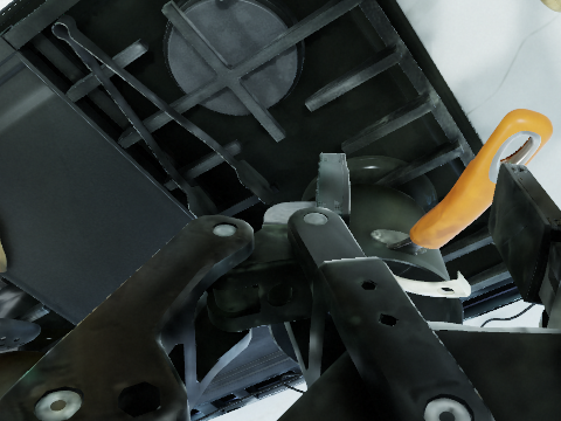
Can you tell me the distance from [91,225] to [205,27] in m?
0.25

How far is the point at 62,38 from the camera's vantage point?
1.518ft

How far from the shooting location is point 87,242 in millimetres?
638

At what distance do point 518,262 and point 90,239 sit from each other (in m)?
0.55

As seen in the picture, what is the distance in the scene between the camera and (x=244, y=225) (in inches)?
4.69

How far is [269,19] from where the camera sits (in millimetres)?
487

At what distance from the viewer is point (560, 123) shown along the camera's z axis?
542mm

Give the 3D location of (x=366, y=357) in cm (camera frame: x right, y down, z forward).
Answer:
(1.2, 2.0, 8.1)

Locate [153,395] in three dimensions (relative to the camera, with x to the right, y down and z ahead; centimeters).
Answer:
(-1.7, 2.5, 8.3)

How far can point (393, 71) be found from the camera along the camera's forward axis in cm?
53.2

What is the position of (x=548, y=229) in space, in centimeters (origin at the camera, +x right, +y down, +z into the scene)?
(6.0, 0.4, 12.8)

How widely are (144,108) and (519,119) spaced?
1.214 feet

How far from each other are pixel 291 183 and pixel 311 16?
21.3 centimetres

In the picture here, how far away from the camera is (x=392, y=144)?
0.59 meters

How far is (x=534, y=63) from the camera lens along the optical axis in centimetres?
50.2

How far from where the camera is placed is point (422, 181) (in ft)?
2.02

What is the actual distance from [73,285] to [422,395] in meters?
0.66

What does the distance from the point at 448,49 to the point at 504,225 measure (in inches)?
15.14

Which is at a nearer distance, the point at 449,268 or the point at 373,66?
the point at 373,66
